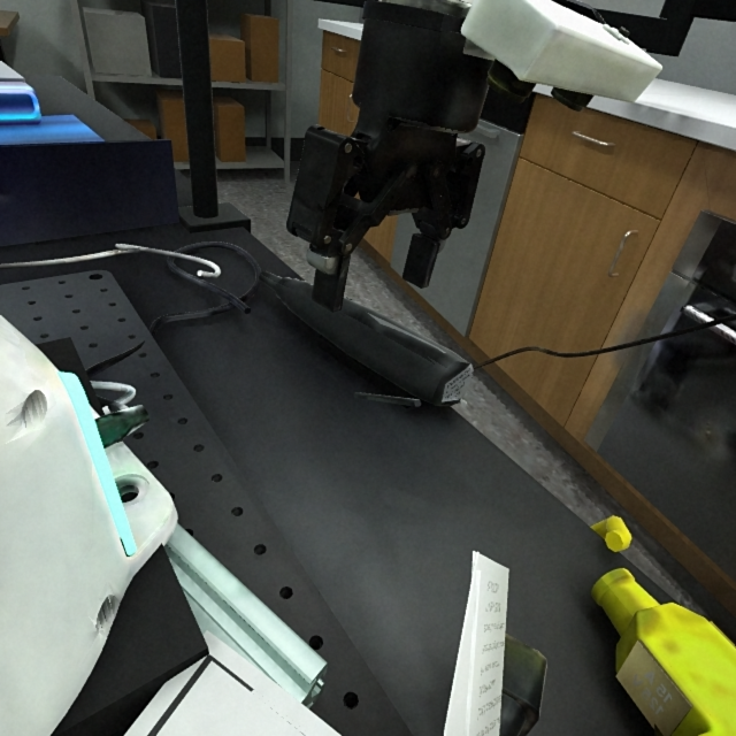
| depth of the spot at pixel (297, 396) | 35 cm. |
| z offset the spot at pixel (565, 224) from the spot at pixel (74, 730) | 108 cm. |
| real distance the spot at pixel (297, 396) to the spot at pixel (645, 405) | 98 cm. |
| camera-to-spot at pixel (645, 405) distance | 109 cm. |
| farther of the spot at pixel (389, 600) and the spot at pixel (727, 234) | The spot at pixel (727, 234). |
| range to the spot at pixel (699, 239) | 93 cm. |
| spatial distance the spot at pixel (74, 730) to the spot at pixel (699, 239) | 110 cm. |
